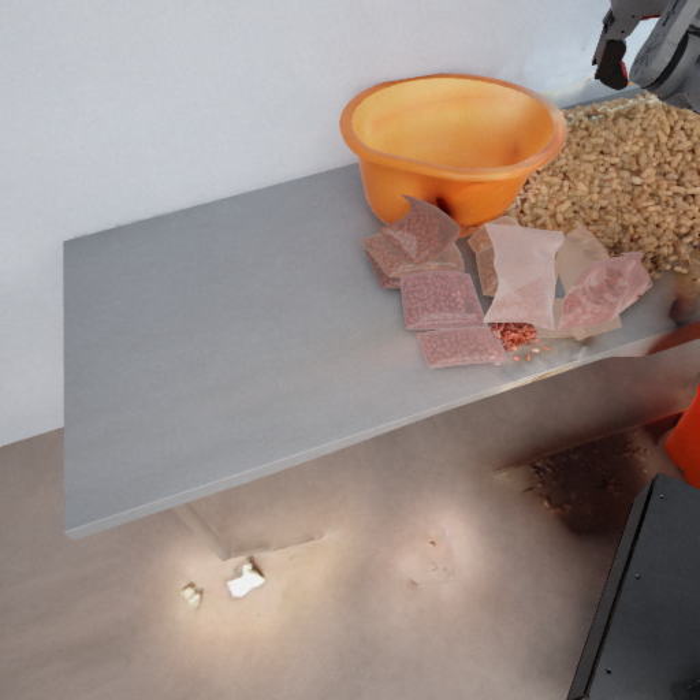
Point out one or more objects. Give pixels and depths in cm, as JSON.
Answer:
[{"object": "kernel bag", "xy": [461, 309], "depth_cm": 109.1}, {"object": "large orange tub", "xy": [477, 163], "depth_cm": 141.7}, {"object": "filled bag", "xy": [438, 234], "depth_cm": 111.8}]

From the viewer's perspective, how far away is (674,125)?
1270mm

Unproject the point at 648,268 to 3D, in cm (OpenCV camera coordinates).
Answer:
(62.9, -17.1, 115.2)

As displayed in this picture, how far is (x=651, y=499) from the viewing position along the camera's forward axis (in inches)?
48.17

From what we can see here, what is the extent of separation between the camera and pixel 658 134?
126.3cm

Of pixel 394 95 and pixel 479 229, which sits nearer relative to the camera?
pixel 479 229

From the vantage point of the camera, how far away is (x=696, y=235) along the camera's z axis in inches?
46.95

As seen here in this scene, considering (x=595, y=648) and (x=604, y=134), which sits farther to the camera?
(x=604, y=134)

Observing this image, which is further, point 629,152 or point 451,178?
point 629,152

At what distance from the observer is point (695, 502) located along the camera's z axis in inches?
47.72

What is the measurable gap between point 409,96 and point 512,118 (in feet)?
0.849

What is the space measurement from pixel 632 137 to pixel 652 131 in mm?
45

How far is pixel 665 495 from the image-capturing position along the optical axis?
4.024ft

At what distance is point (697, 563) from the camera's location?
1137 mm

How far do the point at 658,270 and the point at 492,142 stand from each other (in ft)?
1.681

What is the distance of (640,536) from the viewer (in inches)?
46.39

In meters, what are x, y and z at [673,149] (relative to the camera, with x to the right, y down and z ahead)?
(0.739, -0.458, 1.251)

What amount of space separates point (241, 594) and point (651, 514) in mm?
1084
